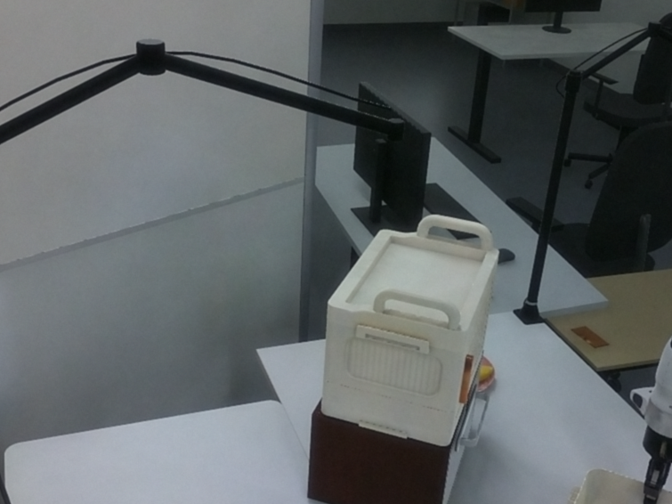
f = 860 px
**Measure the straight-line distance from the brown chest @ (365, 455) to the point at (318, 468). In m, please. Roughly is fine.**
~0.1 metres

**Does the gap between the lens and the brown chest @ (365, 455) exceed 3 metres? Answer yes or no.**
no

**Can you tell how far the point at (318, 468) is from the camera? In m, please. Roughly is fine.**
~1.7 metres

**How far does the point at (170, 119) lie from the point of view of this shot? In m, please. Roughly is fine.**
~2.0 metres

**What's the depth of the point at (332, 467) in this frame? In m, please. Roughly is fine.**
~1.7 metres

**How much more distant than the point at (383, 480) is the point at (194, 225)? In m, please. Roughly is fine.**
~0.6 metres

